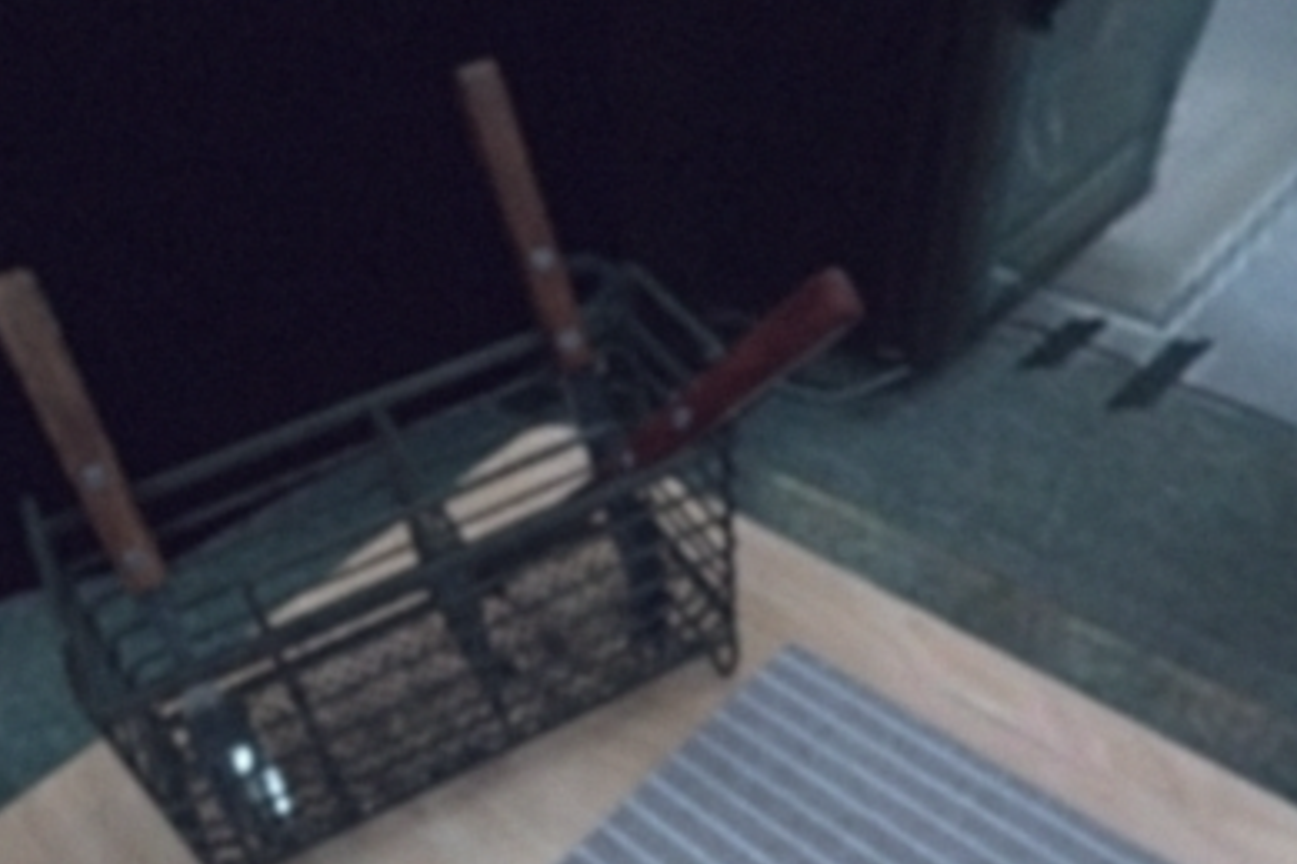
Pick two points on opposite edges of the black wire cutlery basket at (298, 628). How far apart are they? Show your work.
Real size ≈ 20.7 cm
Edge pixels: (90, 720), (739, 467)
Size in pixels = sqrt((739 - 90)^2 + (720 - 467)^2) = 697 px
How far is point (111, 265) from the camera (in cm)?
125.6
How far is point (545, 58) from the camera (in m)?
1.51
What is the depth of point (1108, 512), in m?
1.43
